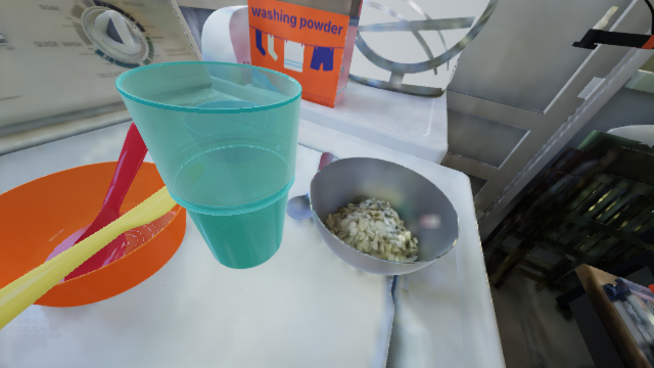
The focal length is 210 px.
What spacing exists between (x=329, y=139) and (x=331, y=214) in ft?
0.650

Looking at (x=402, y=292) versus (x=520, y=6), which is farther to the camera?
(x=520, y=6)

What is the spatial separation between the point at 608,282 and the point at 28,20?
3.531 feet

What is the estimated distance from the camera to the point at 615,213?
0.915 meters

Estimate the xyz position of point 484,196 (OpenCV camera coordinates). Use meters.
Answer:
(0.971, 0.079, 1.288)

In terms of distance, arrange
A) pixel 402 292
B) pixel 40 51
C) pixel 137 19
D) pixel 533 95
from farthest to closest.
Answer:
pixel 533 95 > pixel 137 19 > pixel 40 51 > pixel 402 292

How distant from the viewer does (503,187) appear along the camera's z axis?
1.217 m

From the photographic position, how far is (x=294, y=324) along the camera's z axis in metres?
0.151

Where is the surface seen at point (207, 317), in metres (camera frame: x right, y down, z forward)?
(-0.084, 0.094, 0.148)

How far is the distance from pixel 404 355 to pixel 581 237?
1406 millimetres

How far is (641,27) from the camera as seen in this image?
0.747m

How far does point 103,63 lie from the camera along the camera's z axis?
31.2 cm

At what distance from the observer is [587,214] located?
936mm

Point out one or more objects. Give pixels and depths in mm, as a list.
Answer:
- yellow plastic knife (46, 280): 105 mm
- grey bowl (427, 208): 202 mm
- green cup (249, 141): 96 mm
- oats (406, 254): 181 mm
- large washer dial (118, 29): 310 mm

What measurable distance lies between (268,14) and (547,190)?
1370 mm

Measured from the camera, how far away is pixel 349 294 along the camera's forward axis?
0.172 m

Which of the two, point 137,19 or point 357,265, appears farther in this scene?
point 137,19

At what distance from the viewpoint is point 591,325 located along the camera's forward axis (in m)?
0.439
